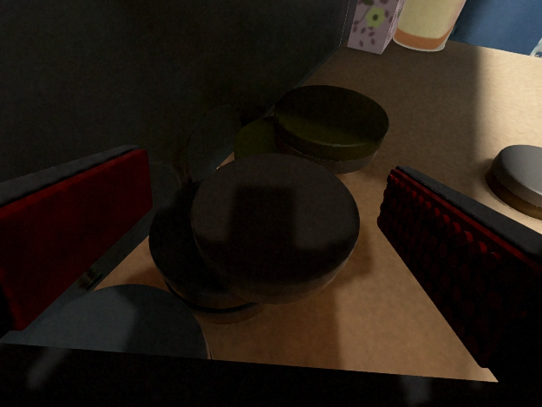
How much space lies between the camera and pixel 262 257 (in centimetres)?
10.9

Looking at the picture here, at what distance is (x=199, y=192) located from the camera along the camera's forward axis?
13.1 centimetres

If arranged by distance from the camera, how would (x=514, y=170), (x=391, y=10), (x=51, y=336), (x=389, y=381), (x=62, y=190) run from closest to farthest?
(x=389, y=381), (x=62, y=190), (x=51, y=336), (x=514, y=170), (x=391, y=10)

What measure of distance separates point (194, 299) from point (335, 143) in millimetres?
117

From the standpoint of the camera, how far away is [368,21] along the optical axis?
44.6 centimetres

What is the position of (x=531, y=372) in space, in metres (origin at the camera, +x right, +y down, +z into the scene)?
(0.040, 0.026, 0.042)

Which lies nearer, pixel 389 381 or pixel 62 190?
pixel 389 381

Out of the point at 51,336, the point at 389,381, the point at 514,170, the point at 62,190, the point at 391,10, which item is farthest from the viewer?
the point at 391,10

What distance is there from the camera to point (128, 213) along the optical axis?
0.271ft

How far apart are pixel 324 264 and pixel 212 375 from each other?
0.091m

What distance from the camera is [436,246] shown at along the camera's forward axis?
6.3 centimetres

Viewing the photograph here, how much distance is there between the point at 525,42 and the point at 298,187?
0.991 m

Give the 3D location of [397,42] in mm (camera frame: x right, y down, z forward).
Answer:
(235, -298, 508)

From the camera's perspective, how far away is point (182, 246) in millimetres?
139

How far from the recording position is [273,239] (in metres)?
0.115

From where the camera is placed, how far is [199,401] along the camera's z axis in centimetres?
2.0

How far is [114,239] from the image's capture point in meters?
0.076

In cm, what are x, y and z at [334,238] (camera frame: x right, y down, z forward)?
(2.7, 1.5, 11.7)

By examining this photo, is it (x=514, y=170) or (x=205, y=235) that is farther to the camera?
(x=514, y=170)

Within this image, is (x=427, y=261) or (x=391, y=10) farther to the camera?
(x=391, y=10)

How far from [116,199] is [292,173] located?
0.288 feet

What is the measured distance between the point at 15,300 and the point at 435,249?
85 millimetres

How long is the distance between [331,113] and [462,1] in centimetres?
45.6
